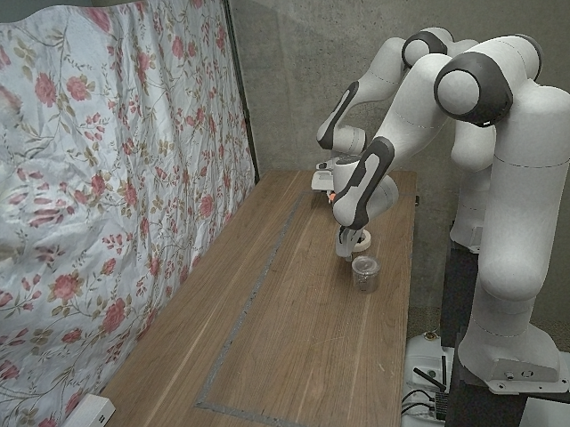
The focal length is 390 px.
Which object lies further away from the lens, the surface at 533,60 or the surface at 339,335? The surface at 339,335 is further.
Which object lies further away from the lens, the surface at 520,296 or the clear jar at 370,276? The clear jar at 370,276 is further.
Which object lies further away from the lens, the surface at 459,289 or the surface at 403,52? The surface at 459,289 is further.
Which object lies further away from the lens, the surface at 404,49 or the surface at 413,318? The surface at 413,318 is further.
how far between the surface at 533,60 and the clear jar at 370,276 Around 67.2 cm, point to point.
Straight-line distance, the surface at 520,296 to the surface at 404,49? Roughly 72.7 cm in a straight line.
